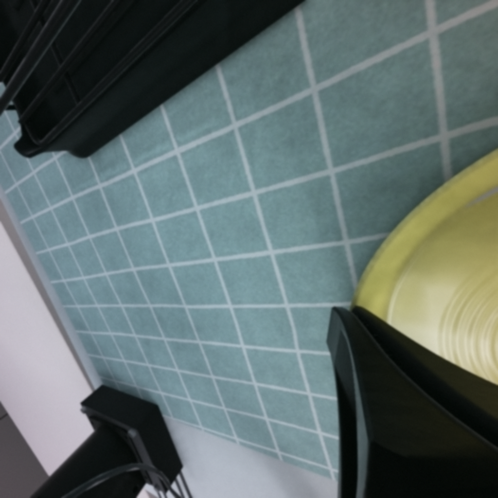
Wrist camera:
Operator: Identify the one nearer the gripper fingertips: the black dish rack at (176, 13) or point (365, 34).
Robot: Point (365, 34)
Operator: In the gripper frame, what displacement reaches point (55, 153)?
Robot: Left: 21.4 cm / up: 6.4 cm / forward: 17.2 cm
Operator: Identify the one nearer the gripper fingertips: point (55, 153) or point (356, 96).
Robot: Point (356, 96)
